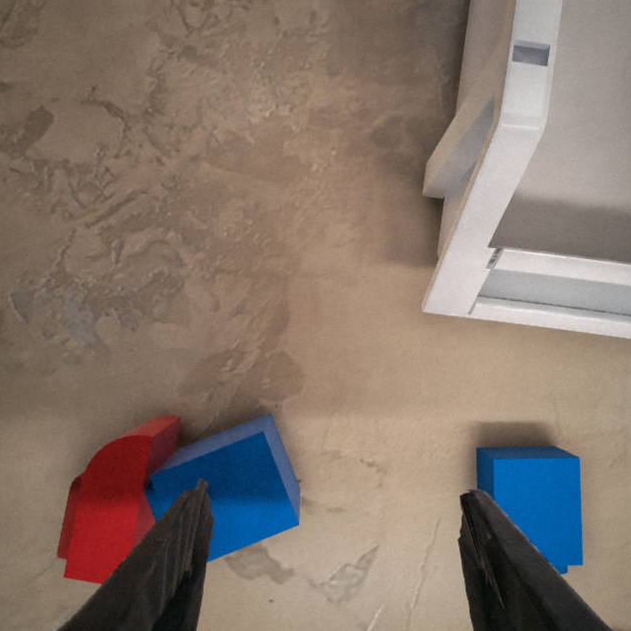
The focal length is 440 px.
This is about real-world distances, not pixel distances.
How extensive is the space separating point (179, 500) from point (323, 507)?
9.1cm

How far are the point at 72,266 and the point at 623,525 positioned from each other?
24.1 cm

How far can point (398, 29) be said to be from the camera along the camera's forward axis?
178 mm

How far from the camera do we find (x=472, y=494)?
0.090 metres

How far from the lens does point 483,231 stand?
118 mm

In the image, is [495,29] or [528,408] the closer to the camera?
[495,29]

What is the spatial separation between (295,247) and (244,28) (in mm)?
91

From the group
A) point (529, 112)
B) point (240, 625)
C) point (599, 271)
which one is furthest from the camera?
point (240, 625)

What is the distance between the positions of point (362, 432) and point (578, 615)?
0.367 ft

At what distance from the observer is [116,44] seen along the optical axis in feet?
0.573

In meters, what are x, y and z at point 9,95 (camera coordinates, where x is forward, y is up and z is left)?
(0.173, 0.087, 0.121)

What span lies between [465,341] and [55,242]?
0.547 feet

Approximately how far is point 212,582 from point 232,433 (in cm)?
6.2

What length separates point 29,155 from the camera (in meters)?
0.173

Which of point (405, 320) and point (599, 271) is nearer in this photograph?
point (599, 271)

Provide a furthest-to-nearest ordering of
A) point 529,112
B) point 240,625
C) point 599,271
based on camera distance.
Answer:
point 240,625 → point 599,271 → point 529,112

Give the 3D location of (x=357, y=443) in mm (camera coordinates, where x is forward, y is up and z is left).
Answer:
(172, -50, -17)

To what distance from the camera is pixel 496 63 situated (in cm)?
10.4

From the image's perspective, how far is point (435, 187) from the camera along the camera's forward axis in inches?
6.48

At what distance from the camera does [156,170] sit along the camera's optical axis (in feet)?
0.569

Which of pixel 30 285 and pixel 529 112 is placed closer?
pixel 529 112

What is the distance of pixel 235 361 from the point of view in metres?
0.172

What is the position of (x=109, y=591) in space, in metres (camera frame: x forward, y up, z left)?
(0.068, -0.043, 0.032)
